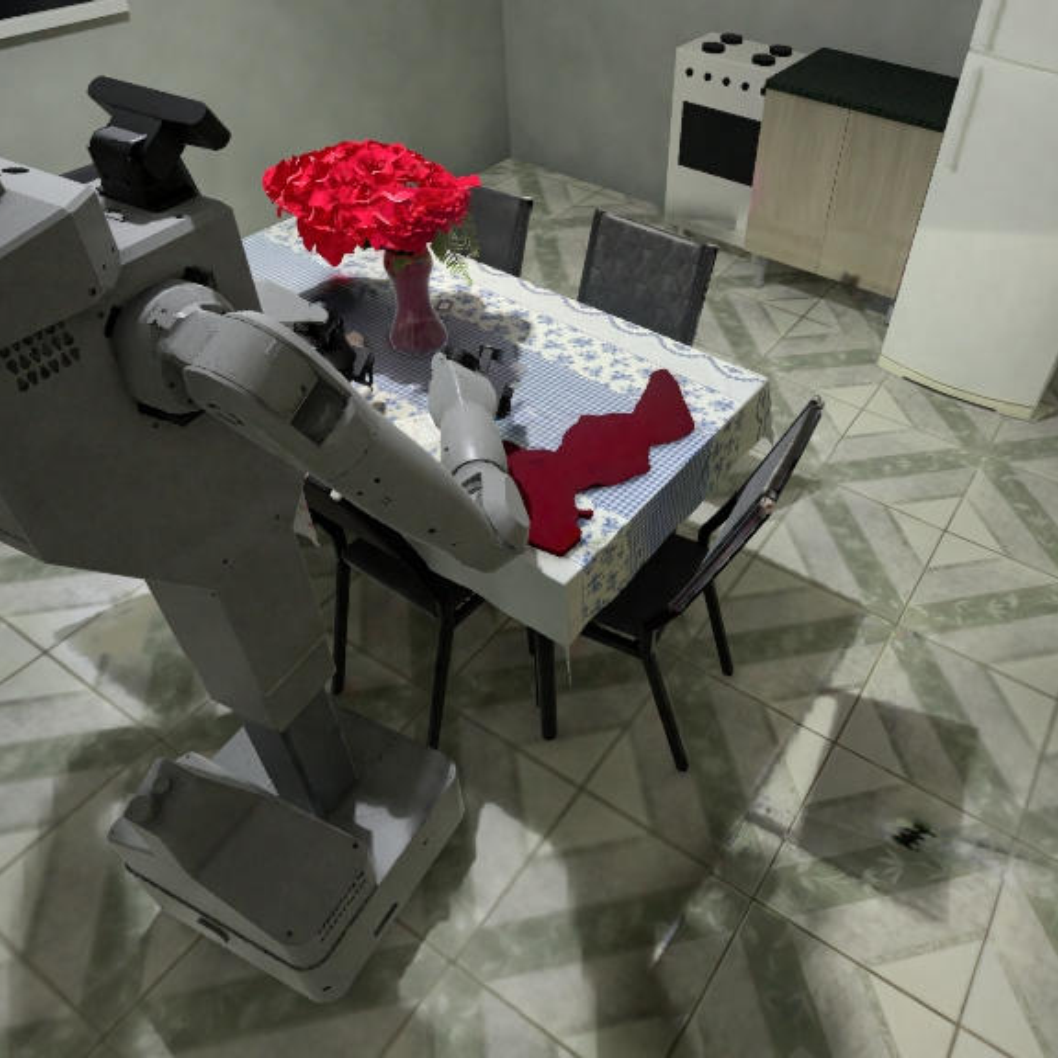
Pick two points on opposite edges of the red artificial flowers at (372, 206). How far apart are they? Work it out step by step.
True size ≈ 21.7 cm
Edges: (366, 249), (381, 143)
Apparent size = √((381 − 366)² + (249 − 143)²) = 107 px
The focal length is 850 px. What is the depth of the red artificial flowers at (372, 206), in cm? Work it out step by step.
Distance = focal length × true size ÷ apparent size = 850 × 21.7 ÷ 107 = 172.4 cm
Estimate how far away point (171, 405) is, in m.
0.988
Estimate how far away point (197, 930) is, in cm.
178.8
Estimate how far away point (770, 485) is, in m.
1.524
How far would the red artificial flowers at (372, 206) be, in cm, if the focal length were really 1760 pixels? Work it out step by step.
Distance = focal length × true size ÷ apparent size = 1760 × 21.7 ÷ 107 = 356.9 cm
